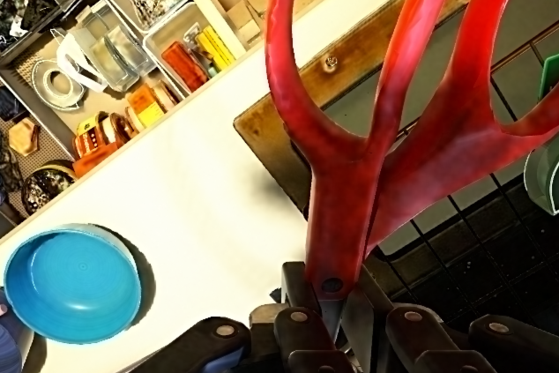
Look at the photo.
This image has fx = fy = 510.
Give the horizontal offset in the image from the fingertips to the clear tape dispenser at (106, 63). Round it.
Left: 16 cm.

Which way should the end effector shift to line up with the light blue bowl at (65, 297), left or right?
Left.

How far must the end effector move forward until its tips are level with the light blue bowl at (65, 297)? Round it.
30 cm.

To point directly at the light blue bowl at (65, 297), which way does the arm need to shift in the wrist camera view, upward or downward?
Down.

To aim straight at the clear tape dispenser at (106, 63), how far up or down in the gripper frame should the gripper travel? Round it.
Up: 8 cm.

